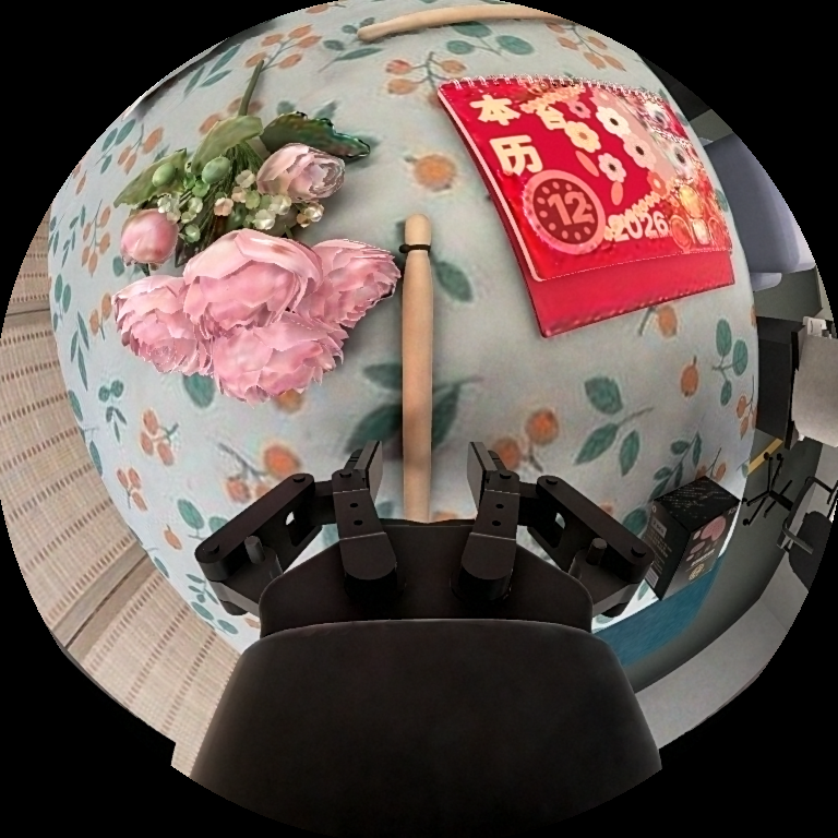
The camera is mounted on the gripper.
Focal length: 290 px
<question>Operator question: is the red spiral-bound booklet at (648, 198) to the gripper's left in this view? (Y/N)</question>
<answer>N</answer>
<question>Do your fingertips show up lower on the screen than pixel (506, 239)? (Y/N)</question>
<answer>Y.</answer>
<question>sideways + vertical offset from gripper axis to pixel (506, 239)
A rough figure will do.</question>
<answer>The sideways and vertical offset from the gripper's axis to pixel (506, 239) is 4 cm to the right and 12 cm up.</answer>
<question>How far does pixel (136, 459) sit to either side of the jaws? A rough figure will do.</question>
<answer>The off-center distance of pixel (136, 459) from the gripper centerline is 26 cm to the left.</answer>
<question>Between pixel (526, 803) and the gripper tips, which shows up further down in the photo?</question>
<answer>Pixel (526, 803) is further down in the photo.</answer>
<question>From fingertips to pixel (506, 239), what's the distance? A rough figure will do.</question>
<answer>Measured from the fingertips, pixel (506, 239) is 13 cm away.</answer>
